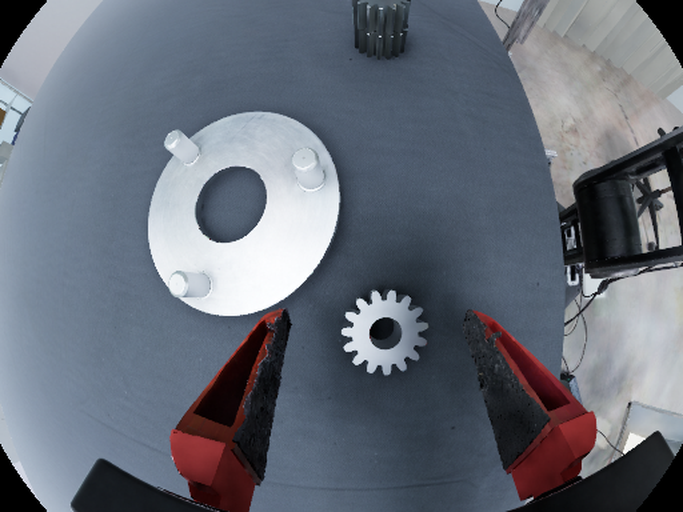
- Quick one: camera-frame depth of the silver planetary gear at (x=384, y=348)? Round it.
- Approximately 5 inches.
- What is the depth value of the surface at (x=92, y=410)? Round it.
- Approximately 6 inches.
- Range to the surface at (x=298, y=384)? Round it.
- Approximately 6 inches.
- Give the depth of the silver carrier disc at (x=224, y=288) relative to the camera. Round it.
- Approximately 6 inches.
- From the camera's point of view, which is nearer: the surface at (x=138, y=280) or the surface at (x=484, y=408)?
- The surface at (x=484, y=408).
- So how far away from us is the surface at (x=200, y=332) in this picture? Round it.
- Approximately 6 inches.
